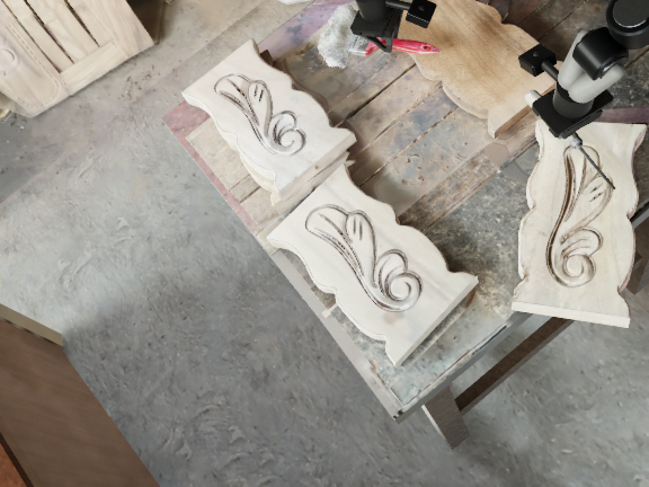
In the comparison between the carved wooden panel located at (369, 257) and the spot at pixel (121, 29), the closer to the camera is the carved wooden panel located at (369, 257).
The red handled brush located at (336, 43) lies at roughly 1.36 metres from the camera.
The camera's distance to the spot at pixel (449, 169) comes out to 1.29 metres.
The red handled brush located at (336, 43) and the spot at pixel (295, 31) are 0.18 metres apart.
The distance from the camera to the spot at pixel (295, 31) is 1.51 metres.
From where the picture was taken, the spot at pixel (203, 136) is about 1.45 metres away.
